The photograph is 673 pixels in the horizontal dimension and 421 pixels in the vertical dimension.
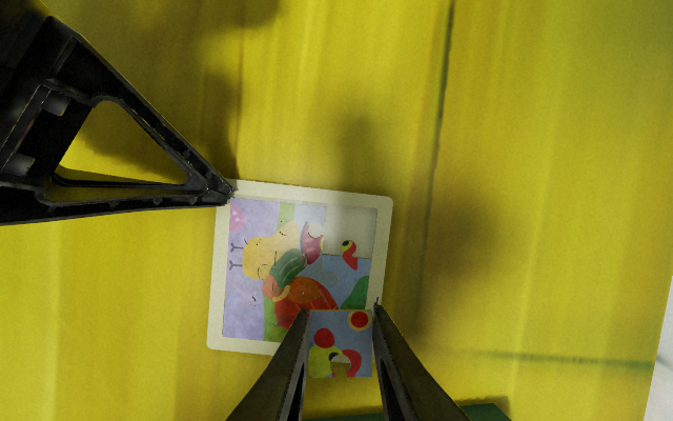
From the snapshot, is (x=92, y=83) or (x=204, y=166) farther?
(x=204, y=166)

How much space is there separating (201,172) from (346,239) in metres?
0.089

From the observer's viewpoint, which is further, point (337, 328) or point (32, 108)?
point (337, 328)

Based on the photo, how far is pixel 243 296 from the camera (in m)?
0.126

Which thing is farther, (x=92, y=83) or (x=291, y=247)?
(x=291, y=247)

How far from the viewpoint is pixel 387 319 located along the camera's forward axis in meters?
0.081

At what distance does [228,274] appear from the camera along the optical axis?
0.411 ft

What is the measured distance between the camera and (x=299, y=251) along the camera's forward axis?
4.91 inches

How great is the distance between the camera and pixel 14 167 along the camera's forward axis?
0.057 meters

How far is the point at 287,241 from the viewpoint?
0.408 feet

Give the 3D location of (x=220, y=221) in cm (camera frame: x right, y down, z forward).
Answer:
(-7.1, 0.7, 12.4)

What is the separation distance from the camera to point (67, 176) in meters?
0.082

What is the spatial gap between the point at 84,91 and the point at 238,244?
3.42 inches

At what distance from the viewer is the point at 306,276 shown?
126 mm

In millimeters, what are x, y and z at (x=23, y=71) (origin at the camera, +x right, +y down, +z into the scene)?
(-79, -35, 51)

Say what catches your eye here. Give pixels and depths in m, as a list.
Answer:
- white framed puzzle board (362, 216): 0.126 m

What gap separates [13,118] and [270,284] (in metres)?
0.110

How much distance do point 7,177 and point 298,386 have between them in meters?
0.112
